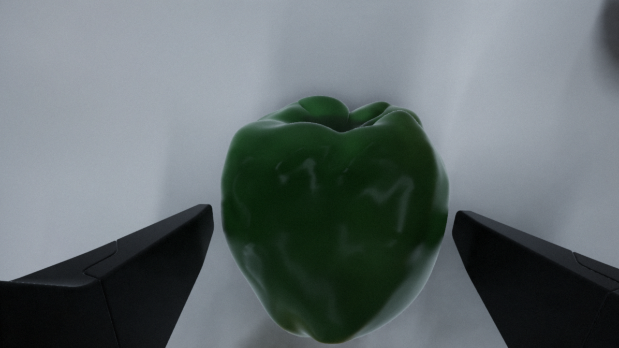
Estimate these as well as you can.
Input: What's the move from fingertips to point [596, 8], per gripper axis? No need to be exact.
Output: 10 centimeters right, 7 centimeters up and 4 centimeters forward
Input: What's the move from fingertips to point [160, 138], per gripper axis? No need to be exact.
Output: 9 centimeters left, 1 centimeter up and 8 centimeters forward
Input: Give the lateral move that would center the gripper on point [489, 207]. No need to be exact.
Output: 7 centimeters right
